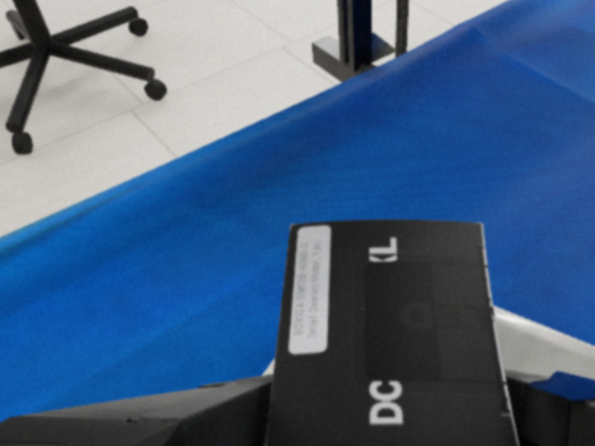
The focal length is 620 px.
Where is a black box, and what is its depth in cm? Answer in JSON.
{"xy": [402, 416], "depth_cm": 11.6}
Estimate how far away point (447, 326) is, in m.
0.130
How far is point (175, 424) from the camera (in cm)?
8.3
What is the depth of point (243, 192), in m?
0.415
